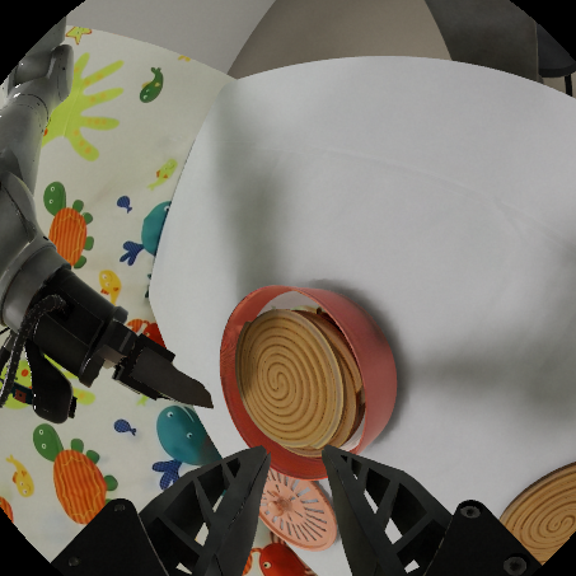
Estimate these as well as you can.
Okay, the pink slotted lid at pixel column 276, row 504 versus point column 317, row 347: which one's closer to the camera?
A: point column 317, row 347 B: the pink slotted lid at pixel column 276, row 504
A
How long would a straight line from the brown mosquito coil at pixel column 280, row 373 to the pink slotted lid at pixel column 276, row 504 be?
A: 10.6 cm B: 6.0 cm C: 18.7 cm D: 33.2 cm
C
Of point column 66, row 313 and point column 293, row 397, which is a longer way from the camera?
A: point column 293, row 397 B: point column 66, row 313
A
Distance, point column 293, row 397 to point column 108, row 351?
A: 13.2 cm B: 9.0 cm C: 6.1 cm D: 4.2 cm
A
